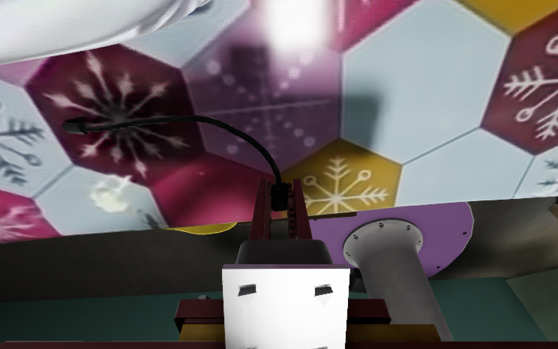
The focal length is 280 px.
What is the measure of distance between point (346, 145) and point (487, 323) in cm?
168.2

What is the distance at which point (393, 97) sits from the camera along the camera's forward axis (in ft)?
0.61

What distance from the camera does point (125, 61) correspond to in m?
0.17

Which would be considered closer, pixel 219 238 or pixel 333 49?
pixel 333 49

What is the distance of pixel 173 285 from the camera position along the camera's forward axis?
5.264 feet

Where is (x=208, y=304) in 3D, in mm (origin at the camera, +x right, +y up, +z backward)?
(-23, -42, -91)

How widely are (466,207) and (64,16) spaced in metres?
0.99

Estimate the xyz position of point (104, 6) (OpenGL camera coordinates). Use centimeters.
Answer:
(-4.2, 4.1, -6.9)

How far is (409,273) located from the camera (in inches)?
29.78

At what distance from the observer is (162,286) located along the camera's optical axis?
5.277 ft

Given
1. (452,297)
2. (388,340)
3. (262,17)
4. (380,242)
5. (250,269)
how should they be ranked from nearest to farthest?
(250,269) < (388,340) < (262,17) < (380,242) < (452,297)

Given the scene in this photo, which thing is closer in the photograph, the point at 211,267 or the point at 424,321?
the point at 424,321

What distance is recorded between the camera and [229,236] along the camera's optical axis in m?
1.36

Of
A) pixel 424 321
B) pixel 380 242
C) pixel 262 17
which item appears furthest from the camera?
pixel 380 242

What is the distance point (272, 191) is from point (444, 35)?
0.437 ft

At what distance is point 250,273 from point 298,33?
14.4 cm

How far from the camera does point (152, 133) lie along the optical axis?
0.20 m

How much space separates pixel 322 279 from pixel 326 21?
0.481ft

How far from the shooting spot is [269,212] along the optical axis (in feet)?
0.45

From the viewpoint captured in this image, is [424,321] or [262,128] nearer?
[262,128]

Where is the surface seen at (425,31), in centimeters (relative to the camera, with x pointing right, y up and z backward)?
(8.3, 8.2, -16.4)

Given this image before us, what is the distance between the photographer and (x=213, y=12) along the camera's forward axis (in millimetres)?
154

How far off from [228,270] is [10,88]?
0.21 meters
